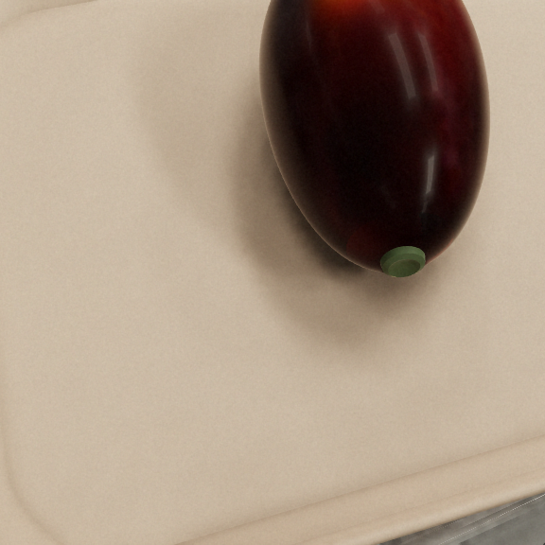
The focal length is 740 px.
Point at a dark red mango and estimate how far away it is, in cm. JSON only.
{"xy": [360, 172], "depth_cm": 18.7}
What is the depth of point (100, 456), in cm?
19.4
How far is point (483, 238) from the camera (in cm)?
23.3
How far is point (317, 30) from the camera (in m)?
0.201
